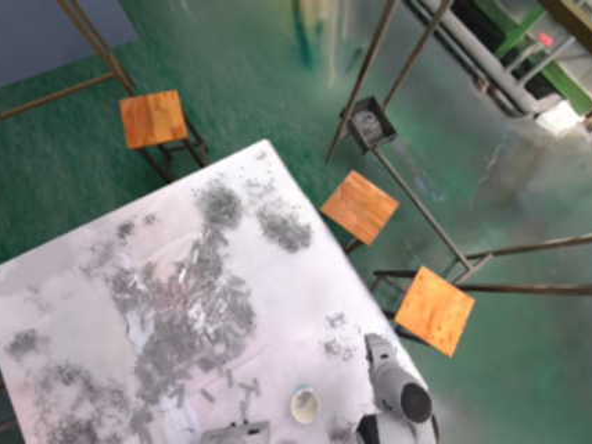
Input: Measure pixel (182, 258) to the stool at (433, 297), straight line. Use cm. Round it. Answer in JSON.
Output: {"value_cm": 113}
Input: How far away does the stool at (433, 297) sit from the point where this was shot? Use cm. Round it. Answer in JSON.
Output: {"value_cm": 120}
Input: So how far away from us is pixel (204, 135) in this picture? Use cm. Round it. Answer in JSON.
Output: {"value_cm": 200}
